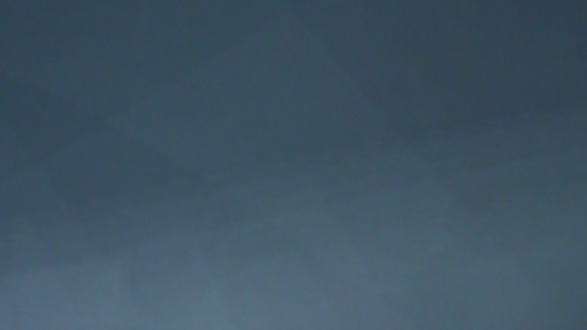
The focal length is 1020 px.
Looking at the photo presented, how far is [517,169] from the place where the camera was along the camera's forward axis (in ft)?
1.127

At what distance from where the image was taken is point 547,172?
0.342 m

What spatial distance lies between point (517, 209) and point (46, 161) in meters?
0.166

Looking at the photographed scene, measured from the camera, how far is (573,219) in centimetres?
33.9

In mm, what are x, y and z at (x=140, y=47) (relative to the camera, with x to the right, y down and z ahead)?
(-56, -43, 367)

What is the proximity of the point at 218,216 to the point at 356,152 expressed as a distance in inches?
2.07

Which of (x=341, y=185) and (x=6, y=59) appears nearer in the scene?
(x=341, y=185)

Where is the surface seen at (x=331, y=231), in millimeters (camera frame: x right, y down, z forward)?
(13, 23, 348)

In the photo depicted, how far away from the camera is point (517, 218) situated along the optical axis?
34.1cm

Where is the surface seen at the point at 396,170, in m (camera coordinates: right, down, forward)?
(0.035, 0.002, 0.349)

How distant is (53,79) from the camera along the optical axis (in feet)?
1.212

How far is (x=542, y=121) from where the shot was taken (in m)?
0.345

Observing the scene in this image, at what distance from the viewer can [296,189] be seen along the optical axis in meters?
0.352

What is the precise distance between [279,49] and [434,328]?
11.0cm

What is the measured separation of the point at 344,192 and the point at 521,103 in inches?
2.64

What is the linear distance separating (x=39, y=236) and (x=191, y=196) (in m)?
0.057

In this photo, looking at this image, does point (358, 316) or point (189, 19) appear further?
point (189, 19)

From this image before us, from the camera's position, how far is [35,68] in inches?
14.60

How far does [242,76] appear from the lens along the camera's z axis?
0.360 meters

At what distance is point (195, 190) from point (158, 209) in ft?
0.049
